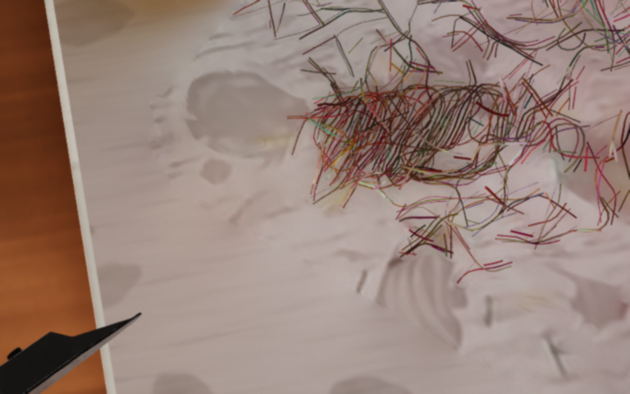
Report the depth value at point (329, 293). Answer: around 24.9 inches
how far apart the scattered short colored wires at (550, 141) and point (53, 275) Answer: around 17.7 inches
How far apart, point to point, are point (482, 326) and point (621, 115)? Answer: around 5.4 inches
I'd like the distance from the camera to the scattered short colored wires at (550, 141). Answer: around 25.3 inches
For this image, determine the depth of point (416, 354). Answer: around 24.8 inches
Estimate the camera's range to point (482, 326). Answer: around 24.9 inches
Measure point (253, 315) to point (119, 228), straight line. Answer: around 3.4 inches
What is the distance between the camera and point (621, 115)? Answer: around 25.5 inches
